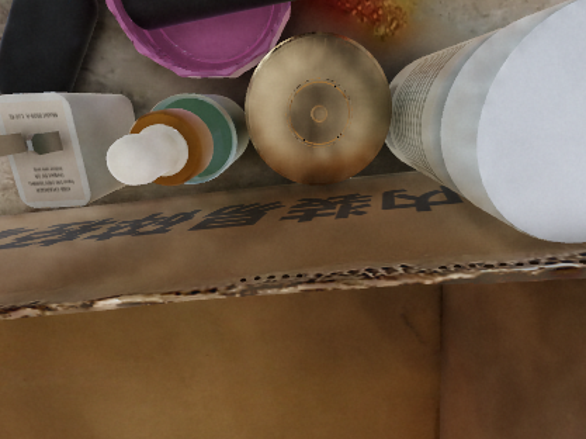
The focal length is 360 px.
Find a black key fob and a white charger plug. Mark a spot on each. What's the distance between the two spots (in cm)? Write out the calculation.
Black key fob: at (47, 4), depth ~ 14.2 cm
White charger plug: at (75, 124), depth ~ 12.3 cm
Gap across the image ~ 5.7 cm
Depth gap = 14.2 - 12.3 = 1.9 cm
Straight-line distance = sqrt(gap across the image**2 + depth gap**2) = sqrt(5.7**2 + 1.9**2) = 6.0 cm
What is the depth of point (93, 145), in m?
0.133
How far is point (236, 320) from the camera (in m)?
0.198
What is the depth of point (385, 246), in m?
0.090
